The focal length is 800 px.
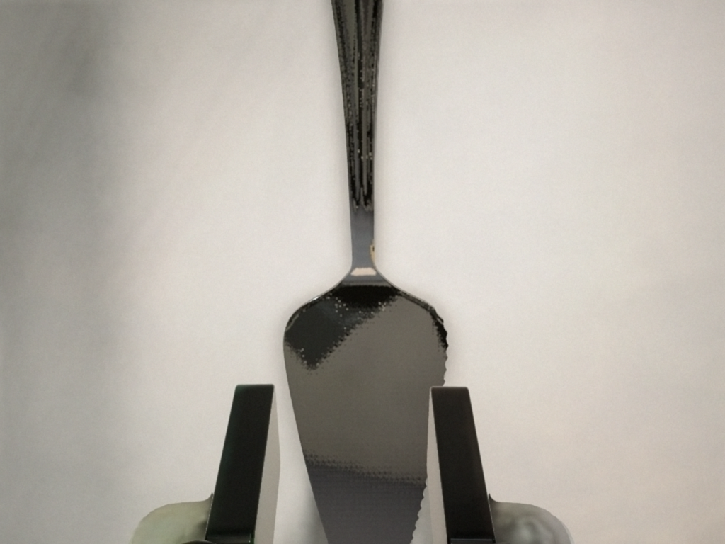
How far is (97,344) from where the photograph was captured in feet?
0.769

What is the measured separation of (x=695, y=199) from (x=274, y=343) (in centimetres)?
12.4

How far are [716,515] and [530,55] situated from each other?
0.566 feet

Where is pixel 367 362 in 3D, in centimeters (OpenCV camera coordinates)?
(0.1, 2.6, 22.9)

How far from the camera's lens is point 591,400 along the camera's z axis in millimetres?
245

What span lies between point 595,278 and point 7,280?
0.542 ft

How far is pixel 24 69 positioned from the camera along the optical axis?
19.5 centimetres

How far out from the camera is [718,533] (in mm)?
272

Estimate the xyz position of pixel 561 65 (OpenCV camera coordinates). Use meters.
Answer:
(0.049, -0.051, 0.195)

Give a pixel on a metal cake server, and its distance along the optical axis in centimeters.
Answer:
[398, 340], 22.7 centimeters

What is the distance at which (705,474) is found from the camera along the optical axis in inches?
10.21

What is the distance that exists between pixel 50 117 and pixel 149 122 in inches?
0.97

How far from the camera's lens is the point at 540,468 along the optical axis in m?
0.258

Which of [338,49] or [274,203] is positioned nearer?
[338,49]

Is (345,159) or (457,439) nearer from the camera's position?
(457,439)

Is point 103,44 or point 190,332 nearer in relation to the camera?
point 103,44

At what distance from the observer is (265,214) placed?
0.703 feet

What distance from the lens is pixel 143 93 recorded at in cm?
19.8
